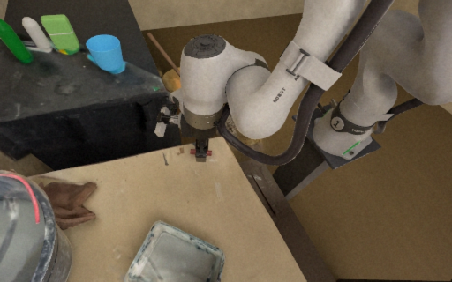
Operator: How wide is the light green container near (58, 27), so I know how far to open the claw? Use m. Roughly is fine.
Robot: roughly 0.10 metres
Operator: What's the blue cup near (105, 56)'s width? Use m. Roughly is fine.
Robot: roughly 0.11 metres
